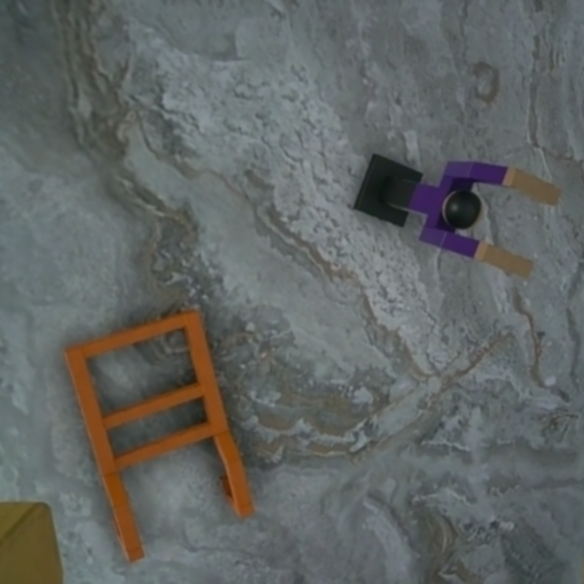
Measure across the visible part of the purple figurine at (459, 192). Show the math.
Actual size ≈ 2.6 cm
Opposite edges: (440, 249), (470, 161)
Size in pixels = √((470 - 440)² + (249 - 161)²) = 93 px
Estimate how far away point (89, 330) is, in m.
0.269
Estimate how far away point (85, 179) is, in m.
0.258
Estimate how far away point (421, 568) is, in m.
0.345
